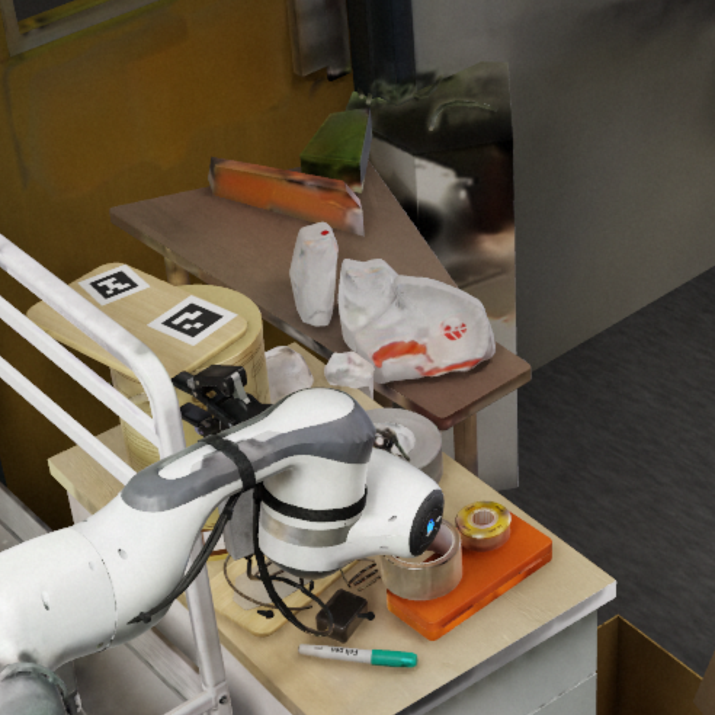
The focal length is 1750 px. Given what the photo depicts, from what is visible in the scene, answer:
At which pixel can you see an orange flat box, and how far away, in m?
[528,552], 2.015 m

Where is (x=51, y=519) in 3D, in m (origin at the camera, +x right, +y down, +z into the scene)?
(-0.578, 0.306, 3.283)

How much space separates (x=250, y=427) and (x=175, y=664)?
1.405 ft

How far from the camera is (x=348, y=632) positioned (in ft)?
6.385

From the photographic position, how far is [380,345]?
2.446 metres

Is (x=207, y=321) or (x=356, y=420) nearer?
(x=356, y=420)

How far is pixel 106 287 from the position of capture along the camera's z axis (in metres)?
2.058

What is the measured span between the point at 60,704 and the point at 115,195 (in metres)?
1.783

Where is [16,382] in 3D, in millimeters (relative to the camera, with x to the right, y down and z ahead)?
(-376, 28, 1924)

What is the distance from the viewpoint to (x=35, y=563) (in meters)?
1.430

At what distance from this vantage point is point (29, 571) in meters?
1.422

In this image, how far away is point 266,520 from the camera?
5.357 ft

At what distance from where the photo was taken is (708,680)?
239.3cm

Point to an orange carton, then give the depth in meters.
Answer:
[321,208], 2.820 meters

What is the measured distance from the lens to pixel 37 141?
2.916m

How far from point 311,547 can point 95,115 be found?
1.530 meters

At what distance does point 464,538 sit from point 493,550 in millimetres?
37

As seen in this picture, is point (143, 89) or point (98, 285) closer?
point (98, 285)

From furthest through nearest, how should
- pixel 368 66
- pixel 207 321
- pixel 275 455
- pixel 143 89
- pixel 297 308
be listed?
pixel 368 66
pixel 143 89
pixel 297 308
pixel 207 321
pixel 275 455

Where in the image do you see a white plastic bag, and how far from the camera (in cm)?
[446, 320], 242.5 cm
